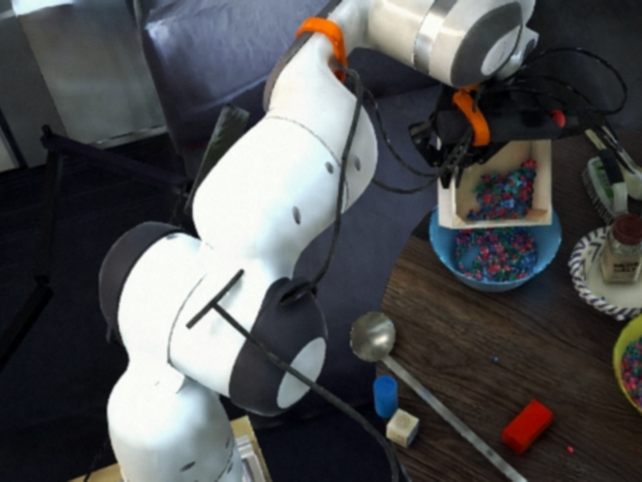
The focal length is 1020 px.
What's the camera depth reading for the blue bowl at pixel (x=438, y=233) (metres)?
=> 1.42 m
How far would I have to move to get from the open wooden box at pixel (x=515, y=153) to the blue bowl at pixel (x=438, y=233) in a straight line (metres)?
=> 0.15 m
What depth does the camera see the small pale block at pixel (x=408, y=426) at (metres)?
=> 1.27 m
